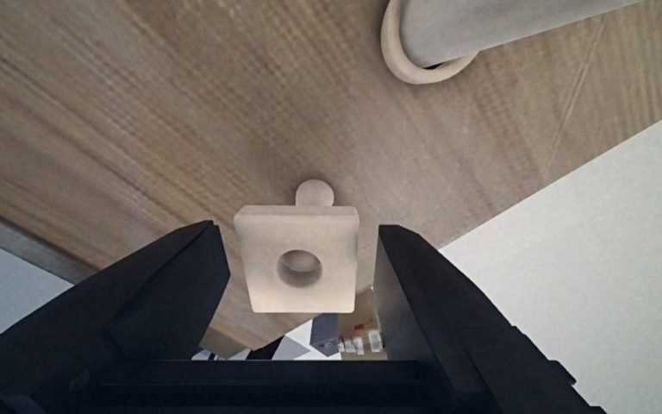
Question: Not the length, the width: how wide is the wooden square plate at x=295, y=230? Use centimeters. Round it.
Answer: 4 centimeters

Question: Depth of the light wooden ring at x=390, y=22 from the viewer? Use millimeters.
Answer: 82 millimeters

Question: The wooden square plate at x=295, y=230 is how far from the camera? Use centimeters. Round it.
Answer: 7 centimeters

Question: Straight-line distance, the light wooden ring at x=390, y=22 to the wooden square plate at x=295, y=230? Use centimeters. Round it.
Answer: 9 centimeters

